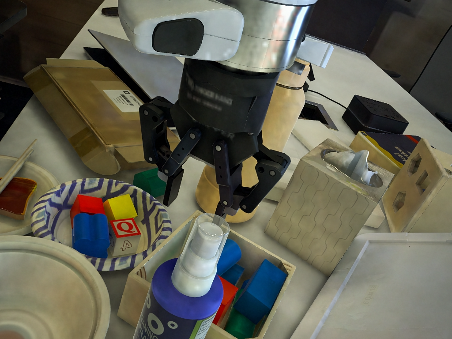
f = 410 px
Operator: Tell me if the tissue box at (313, 215) is wider than 10 in.
Options: Yes | No
Robot: No
Operator: What's the end-to-end length of the tissue box at (313, 215)?
Options: 6.4 in | 37.4 in | 20.8 in | 11.6 in
Robot: 6.4 in
Operator: What's the range from the camera to the letter block at (127, 230)?
Options: 17.8 in | 26.9 in | 61.5 in | 40.7 in
Robot: 17.8 in
Operator: How far is the tissue box at (313, 215) from where the picture was taken?
Options: 10.6 in | 20.8 in | 29.2 in | 14.8 in
Robot: 20.8 in
Operator: What's the depth of the cardboard package in this frame?
Options: 25.5 in | 53.3 in
Robot: 25.5 in
